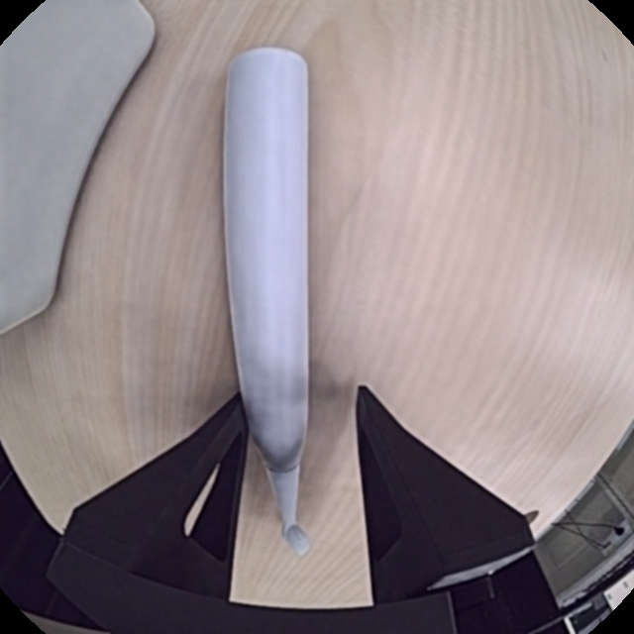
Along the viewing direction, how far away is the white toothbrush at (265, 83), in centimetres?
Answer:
It's about 5.7 cm away.
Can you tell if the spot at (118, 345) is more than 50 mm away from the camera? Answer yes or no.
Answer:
yes
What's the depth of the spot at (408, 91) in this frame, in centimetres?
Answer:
Close to 7.8 cm.
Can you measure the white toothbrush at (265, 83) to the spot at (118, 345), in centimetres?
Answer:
About 11.7 cm apart.
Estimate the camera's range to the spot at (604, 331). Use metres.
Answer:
Somewhere near 0.111 m.
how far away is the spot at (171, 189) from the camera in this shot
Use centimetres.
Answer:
Roughly 8.8 cm.
